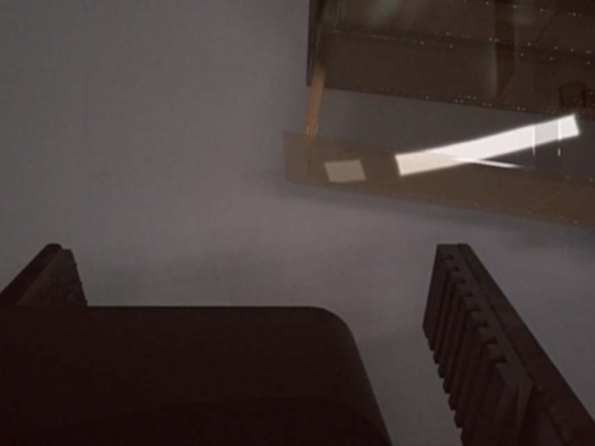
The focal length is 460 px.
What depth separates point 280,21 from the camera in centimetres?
22.0

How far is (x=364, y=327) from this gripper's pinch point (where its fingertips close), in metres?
0.070

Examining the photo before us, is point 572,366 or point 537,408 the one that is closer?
point 537,408

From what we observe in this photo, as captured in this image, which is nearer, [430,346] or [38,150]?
[430,346]

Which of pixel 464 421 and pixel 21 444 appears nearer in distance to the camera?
pixel 21 444

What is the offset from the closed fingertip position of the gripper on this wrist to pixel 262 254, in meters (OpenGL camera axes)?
(-0.004, 0.003, -0.068)

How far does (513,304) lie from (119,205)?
0.503 feet

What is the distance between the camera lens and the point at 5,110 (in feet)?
0.652

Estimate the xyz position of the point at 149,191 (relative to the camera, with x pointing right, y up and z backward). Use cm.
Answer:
(-5.9, 1.2, -18.5)

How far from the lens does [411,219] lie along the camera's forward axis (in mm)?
181

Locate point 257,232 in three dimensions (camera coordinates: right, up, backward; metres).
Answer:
(-0.015, -0.004, -0.178)

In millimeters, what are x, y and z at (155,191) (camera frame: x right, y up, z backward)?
(-57, 13, -185)

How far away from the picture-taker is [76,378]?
0.060ft

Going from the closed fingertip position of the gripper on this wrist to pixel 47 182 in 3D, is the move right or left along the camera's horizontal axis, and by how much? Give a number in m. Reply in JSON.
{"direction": "left", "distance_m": 0.091}

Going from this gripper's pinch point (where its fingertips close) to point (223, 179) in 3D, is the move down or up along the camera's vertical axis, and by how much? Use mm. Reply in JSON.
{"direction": "up", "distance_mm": 33}

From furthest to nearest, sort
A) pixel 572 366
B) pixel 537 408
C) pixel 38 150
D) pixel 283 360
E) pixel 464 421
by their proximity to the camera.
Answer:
pixel 38 150 > pixel 572 366 > pixel 464 421 > pixel 537 408 > pixel 283 360

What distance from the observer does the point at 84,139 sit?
0.635 ft

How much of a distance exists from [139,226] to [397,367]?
0.356 feet

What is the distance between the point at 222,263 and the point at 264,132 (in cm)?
6.0

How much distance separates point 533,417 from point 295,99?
162 millimetres

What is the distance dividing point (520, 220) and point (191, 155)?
13.4 cm

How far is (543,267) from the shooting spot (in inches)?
6.87

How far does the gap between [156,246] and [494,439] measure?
0.135 m

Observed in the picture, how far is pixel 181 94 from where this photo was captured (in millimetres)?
203

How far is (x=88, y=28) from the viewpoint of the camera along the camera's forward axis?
21.7 centimetres

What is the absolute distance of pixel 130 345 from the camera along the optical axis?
0.022 metres

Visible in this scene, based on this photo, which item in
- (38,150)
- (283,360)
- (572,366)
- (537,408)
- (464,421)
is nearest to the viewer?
(283,360)
